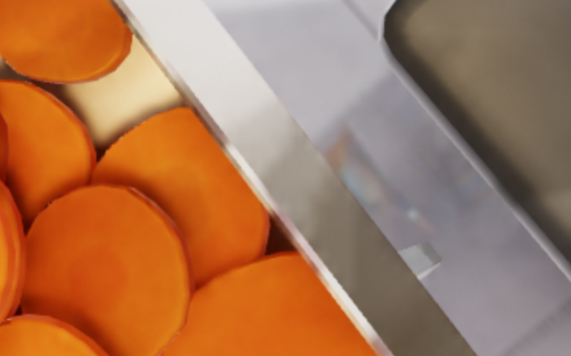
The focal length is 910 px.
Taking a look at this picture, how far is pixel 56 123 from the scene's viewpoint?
0.551 feet

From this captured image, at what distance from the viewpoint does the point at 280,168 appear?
0.424ft

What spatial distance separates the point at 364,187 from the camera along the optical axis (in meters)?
1.02

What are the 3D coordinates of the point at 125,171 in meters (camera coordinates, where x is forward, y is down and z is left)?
(0.165, -0.001, 0.028)

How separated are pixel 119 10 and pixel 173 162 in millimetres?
45

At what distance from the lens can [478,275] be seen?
98.2cm

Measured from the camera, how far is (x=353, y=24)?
102.8 cm

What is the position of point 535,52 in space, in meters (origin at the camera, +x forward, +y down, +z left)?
(0.754, -0.107, -0.211)

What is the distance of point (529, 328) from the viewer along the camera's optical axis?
0.96 metres

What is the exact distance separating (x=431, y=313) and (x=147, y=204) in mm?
52

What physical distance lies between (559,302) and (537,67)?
1.037ft

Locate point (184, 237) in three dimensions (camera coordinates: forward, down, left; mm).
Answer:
(159, 10, 17)

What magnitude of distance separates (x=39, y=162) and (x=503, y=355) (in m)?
0.88

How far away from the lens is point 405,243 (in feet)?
3.30

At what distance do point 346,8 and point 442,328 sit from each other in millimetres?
913

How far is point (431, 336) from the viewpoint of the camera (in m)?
0.14

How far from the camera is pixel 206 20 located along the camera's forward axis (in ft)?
0.52

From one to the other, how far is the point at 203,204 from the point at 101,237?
0.02 m
